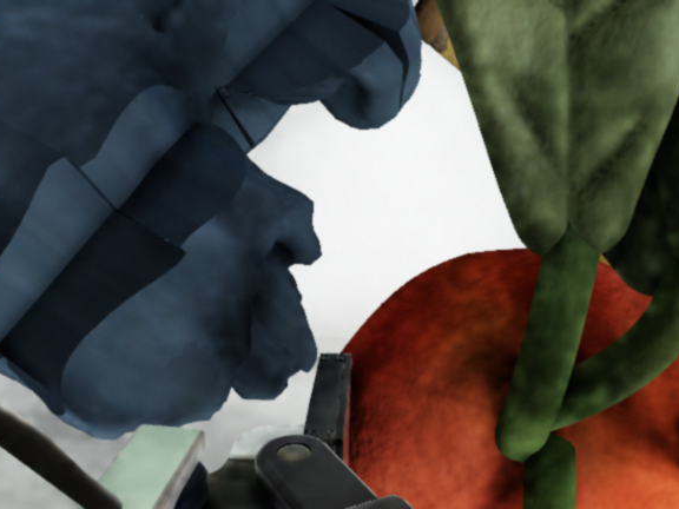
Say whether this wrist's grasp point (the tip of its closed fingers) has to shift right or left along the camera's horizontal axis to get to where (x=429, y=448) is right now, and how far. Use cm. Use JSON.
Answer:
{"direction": "left", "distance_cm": 2.2}

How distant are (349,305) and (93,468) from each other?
0.147m

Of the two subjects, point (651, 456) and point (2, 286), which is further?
point (2, 286)

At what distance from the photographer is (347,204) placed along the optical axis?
1.224 feet

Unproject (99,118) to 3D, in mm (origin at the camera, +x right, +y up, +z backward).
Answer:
(-68, 39, -219)

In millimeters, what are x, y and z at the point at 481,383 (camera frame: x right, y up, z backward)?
(26, -23, -135)

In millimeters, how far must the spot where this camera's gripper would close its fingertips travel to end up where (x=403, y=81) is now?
153

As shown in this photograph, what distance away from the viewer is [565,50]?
0.123 meters

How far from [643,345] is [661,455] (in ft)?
0.093

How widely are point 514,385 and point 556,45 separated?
5.8 centimetres

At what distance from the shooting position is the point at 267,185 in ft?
0.790

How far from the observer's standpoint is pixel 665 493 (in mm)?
139

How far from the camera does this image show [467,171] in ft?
1.197

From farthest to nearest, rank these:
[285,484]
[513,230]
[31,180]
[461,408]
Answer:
[513,230] → [31,180] → [461,408] → [285,484]

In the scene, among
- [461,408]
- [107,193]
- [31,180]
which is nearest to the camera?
[461,408]

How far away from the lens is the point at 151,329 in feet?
0.773

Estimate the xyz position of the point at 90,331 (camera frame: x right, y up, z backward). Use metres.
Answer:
(-0.073, -0.023, -0.226)

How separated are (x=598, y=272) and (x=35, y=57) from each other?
0.595ft

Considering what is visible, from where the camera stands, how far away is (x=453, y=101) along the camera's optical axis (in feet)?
1.170

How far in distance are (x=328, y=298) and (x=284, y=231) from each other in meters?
0.143

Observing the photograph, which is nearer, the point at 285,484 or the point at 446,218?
the point at 285,484

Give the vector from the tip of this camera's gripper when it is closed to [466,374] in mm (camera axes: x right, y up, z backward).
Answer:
(-15, 7, 31)

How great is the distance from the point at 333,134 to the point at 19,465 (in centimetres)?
19.4

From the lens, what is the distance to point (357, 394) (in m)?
0.148

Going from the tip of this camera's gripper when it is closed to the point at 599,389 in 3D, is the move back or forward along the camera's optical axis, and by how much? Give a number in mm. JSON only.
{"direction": "back", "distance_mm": 42}

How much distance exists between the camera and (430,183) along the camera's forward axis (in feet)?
1.206

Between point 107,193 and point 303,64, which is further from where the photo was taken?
point 303,64
